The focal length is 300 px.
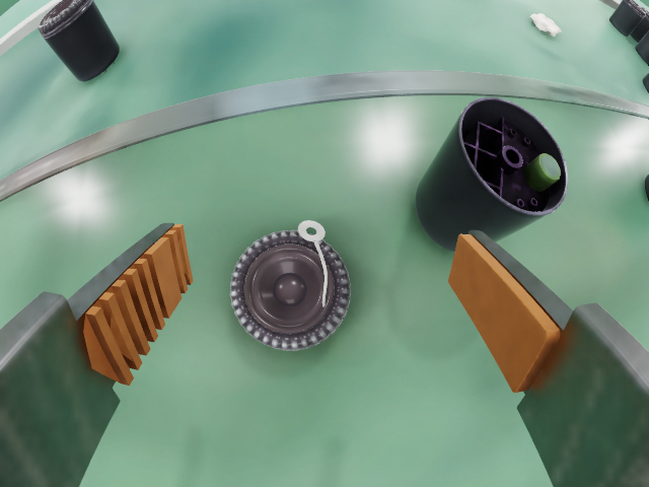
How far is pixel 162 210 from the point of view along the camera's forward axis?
17.9cm

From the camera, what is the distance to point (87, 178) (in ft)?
0.61

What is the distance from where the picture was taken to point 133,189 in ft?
0.60

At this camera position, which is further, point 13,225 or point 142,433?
point 13,225

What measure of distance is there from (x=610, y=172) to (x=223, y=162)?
0.35m

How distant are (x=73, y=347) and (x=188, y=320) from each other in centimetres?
14.0

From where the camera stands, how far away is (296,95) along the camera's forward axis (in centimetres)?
19.9

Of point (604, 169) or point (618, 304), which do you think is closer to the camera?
point (618, 304)

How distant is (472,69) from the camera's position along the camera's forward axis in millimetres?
220

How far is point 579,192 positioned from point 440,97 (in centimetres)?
14.5

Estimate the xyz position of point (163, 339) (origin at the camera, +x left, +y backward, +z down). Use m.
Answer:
(0.097, -0.158, 0.058)

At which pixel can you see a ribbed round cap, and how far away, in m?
(303,274), 0.151 m

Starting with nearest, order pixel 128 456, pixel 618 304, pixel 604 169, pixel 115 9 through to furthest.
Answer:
1. pixel 128 456
2. pixel 618 304
3. pixel 604 169
4. pixel 115 9

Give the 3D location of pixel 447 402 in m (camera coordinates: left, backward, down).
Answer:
(-0.072, -0.150, 0.093)

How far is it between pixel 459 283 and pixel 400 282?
10.3 cm

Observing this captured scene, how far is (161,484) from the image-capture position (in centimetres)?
13.1

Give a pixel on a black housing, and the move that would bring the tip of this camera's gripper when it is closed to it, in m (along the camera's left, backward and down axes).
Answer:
(470, 174), offset (-0.059, -0.037, -0.031)

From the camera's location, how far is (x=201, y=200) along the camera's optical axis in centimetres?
18.1

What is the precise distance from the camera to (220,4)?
24.5 centimetres
